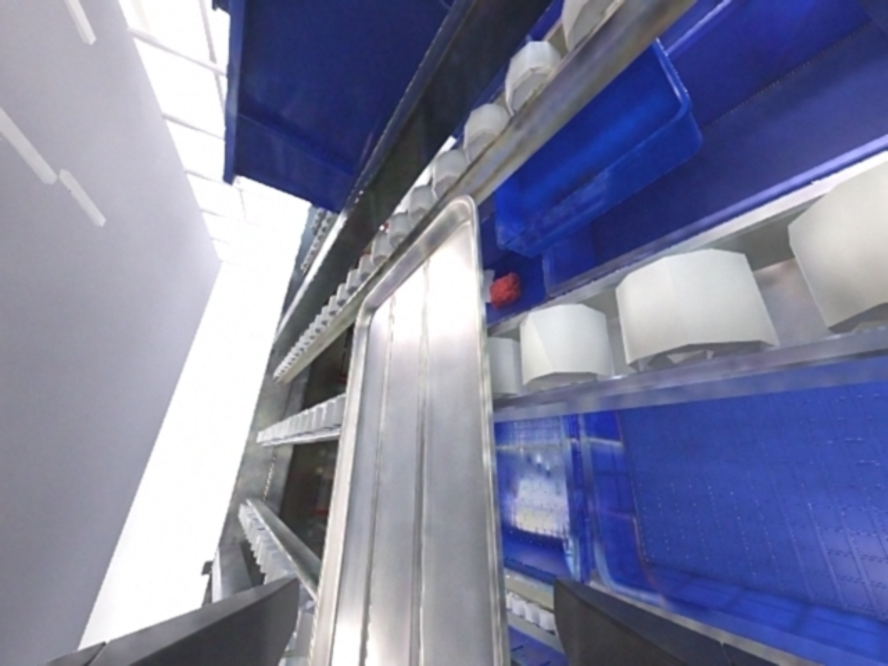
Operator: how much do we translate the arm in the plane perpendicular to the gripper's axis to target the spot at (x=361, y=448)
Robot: 2 inches to the left; 0 inches up
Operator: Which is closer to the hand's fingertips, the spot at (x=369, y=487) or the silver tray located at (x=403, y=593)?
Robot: the silver tray located at (x=403, y=593)
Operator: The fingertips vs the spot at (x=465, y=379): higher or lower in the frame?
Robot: lower
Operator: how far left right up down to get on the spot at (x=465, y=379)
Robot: 1 inch to the right; 2 inches up
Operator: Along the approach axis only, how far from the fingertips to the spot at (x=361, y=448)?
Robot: 5 inches
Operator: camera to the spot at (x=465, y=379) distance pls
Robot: 5 inches
